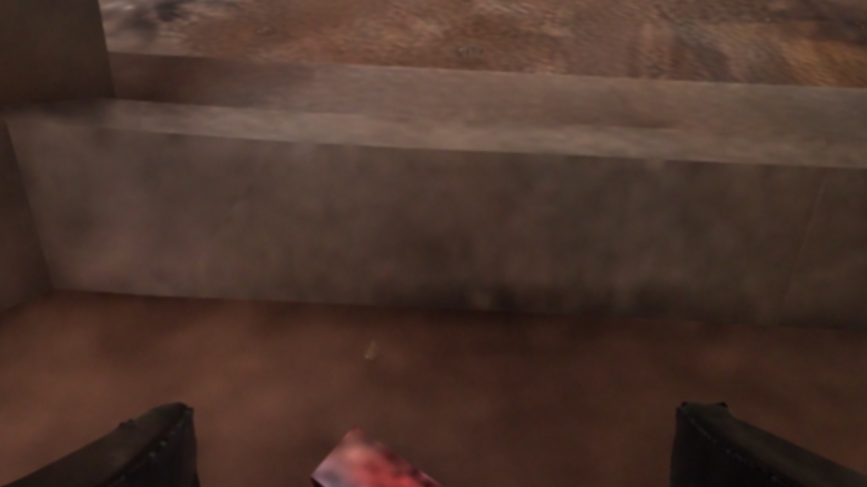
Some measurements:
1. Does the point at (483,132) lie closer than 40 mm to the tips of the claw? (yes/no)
No
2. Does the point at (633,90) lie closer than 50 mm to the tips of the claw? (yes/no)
No
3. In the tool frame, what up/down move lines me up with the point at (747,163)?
Up 20 mm
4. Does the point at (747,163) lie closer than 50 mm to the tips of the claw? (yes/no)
No
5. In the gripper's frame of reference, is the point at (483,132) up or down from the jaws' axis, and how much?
Up 22 mm
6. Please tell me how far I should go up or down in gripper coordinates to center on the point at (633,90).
Up 17 mm
